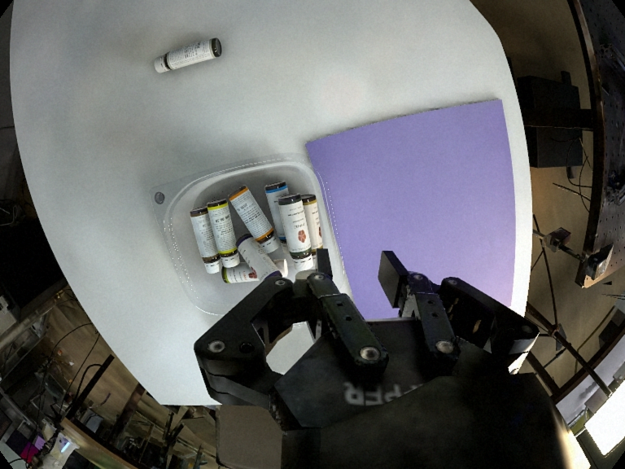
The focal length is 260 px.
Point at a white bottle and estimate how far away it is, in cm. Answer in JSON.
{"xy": [202, 215], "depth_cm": 27.4}
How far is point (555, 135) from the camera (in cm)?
77.4
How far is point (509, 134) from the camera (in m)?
0.258
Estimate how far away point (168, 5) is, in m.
0.203
